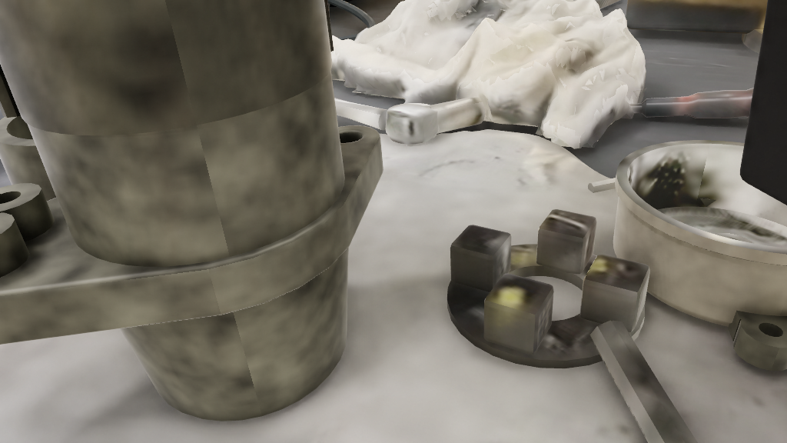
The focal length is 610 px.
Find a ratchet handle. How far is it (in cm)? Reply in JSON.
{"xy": [423, 118], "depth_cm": 27.7}
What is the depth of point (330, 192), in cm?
13.1
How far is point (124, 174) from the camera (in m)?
0.107
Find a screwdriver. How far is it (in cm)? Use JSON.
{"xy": [720, 102], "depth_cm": 27.9}
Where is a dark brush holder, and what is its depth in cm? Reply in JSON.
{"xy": [513, 324], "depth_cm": 15.0}
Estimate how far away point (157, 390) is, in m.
0.150
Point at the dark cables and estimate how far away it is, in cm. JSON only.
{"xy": [371, 22], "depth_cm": 48.5}
